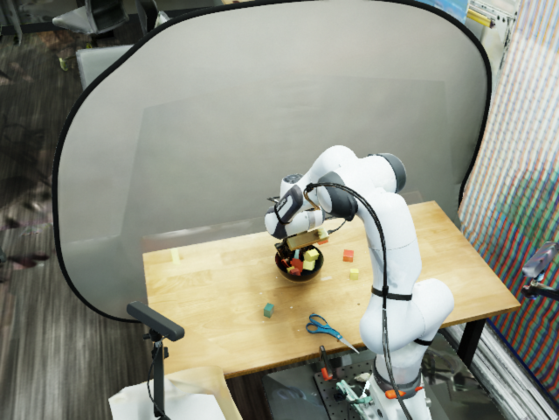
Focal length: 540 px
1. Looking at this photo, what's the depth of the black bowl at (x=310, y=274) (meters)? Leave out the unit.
1.84
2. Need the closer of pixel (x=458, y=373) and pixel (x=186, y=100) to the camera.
pixel (x=458, y=373)
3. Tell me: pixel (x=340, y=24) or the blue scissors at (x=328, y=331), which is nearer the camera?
blue scissors at (x=328, y=331)
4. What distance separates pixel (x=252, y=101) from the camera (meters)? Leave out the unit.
2.11
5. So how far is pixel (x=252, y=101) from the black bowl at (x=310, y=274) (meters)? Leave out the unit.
0.72
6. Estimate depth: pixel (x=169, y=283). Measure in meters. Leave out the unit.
1.90
